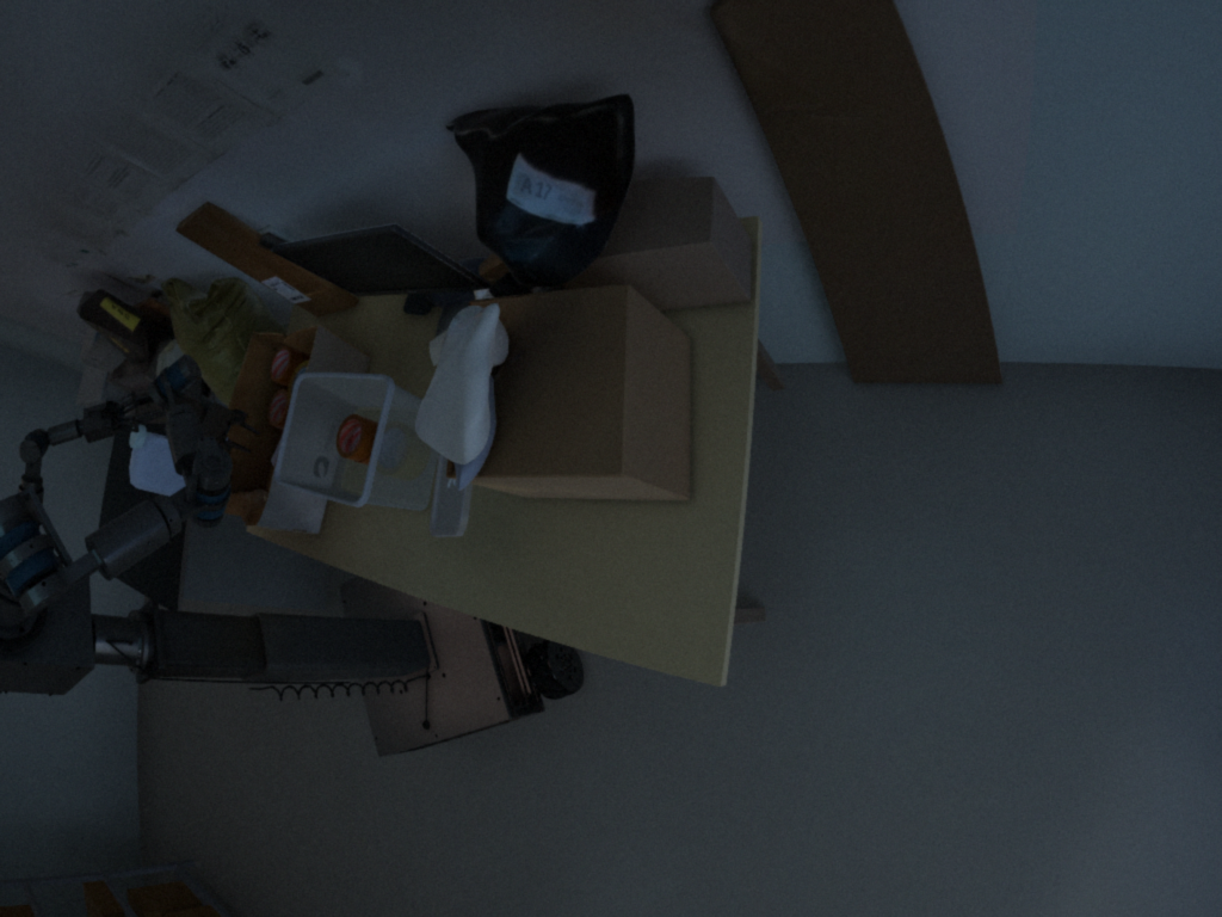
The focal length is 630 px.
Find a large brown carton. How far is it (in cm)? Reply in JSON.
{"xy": [628, 412], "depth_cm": 84.4}
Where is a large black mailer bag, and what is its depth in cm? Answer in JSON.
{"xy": [569, 161], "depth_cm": 78.3}
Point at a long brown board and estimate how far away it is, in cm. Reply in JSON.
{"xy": [905, 272], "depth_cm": 106.4}
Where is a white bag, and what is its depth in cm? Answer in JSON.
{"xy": [460, 383], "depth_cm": 83.8}
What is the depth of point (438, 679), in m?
1.685
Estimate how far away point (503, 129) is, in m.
0.795
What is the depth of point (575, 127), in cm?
74.8
